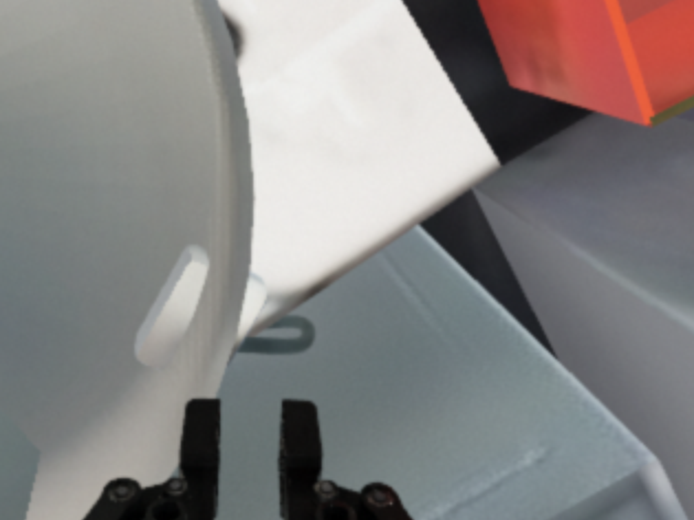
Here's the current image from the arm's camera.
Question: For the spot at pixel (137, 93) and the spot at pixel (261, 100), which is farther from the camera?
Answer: The spot at pixel (261, 100)

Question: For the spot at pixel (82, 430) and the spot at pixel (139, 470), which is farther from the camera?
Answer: The spot at pixel (82, 430)

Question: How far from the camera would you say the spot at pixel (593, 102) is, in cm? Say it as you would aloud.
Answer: Twenty-three centimetres

